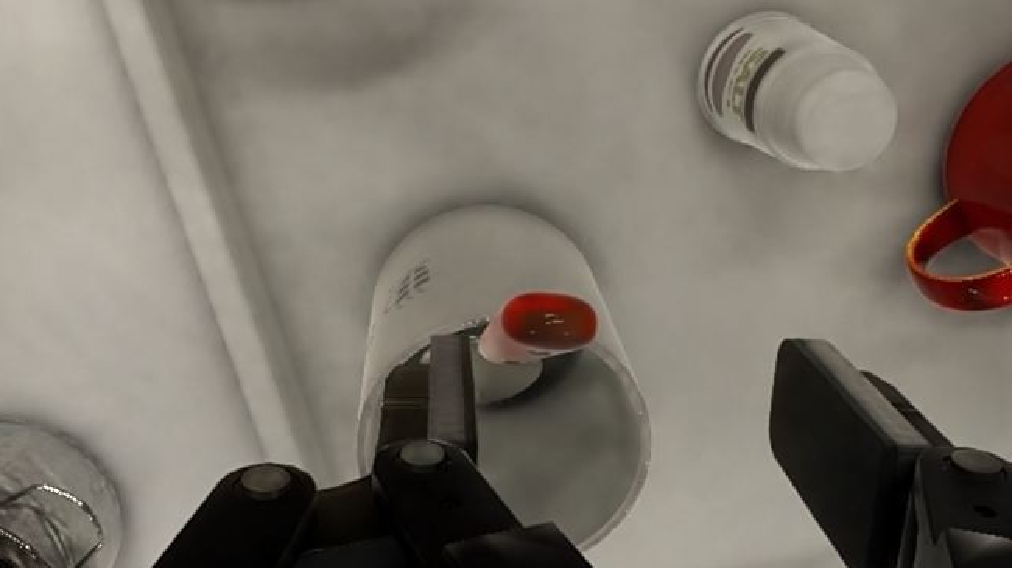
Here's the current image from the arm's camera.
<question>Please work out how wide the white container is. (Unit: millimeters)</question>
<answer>38mm</answer>
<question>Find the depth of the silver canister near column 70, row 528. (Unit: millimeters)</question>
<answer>346mm</answer>
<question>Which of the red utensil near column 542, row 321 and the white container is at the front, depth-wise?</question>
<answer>the red utensil</answer>
